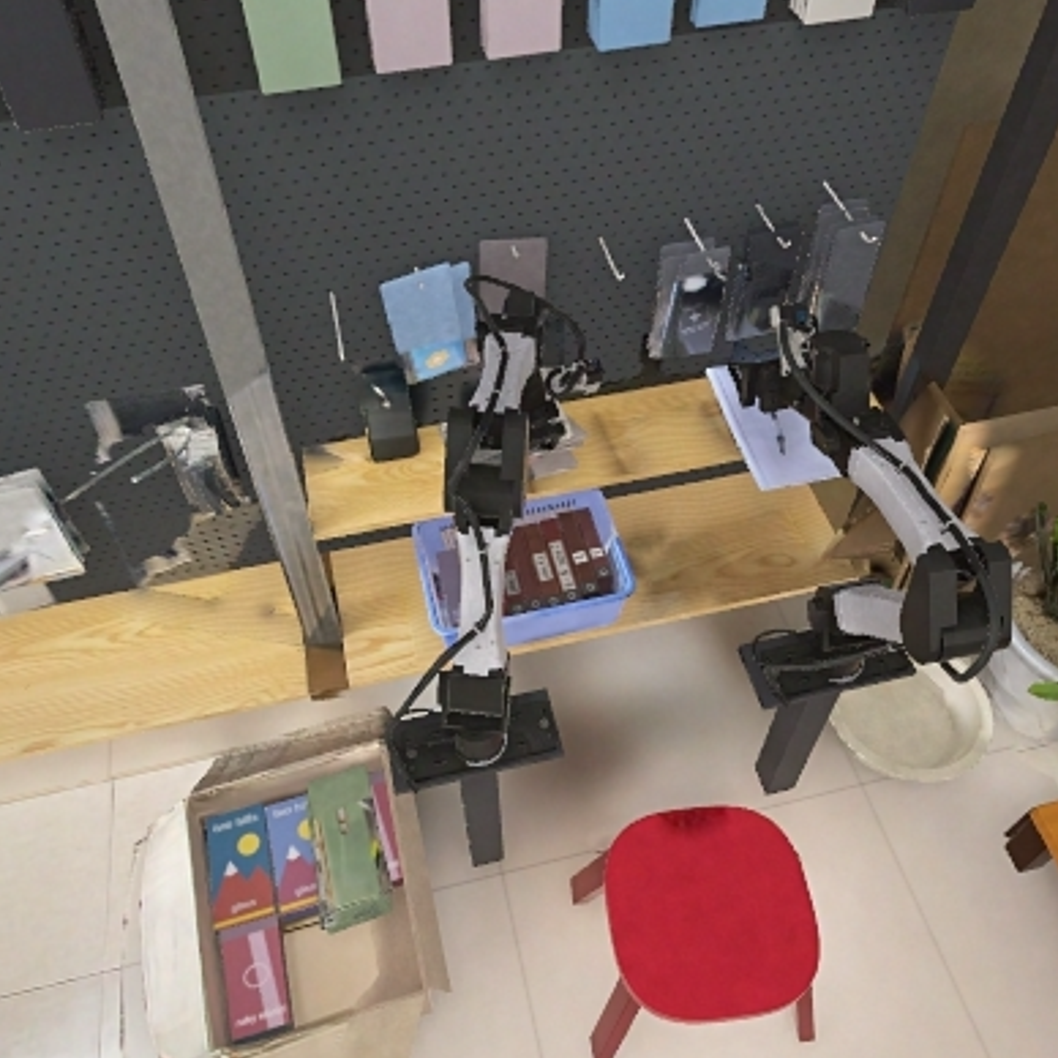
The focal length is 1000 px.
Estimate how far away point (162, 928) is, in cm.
147.9
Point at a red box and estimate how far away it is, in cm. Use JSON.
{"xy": [257, 985], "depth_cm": 147.1}
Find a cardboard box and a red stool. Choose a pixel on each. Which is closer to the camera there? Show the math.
Cardboard box: at (399, 969), depth ≈ 151.3 cm
Red stool: at (685, 923), depth ≈ 130.2 cm
Depths: 130.2 < 151.3
Closer: red stool
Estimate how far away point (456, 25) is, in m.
1.155
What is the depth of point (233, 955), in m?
1.498
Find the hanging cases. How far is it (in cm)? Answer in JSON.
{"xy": [835, 276], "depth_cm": 143.3}
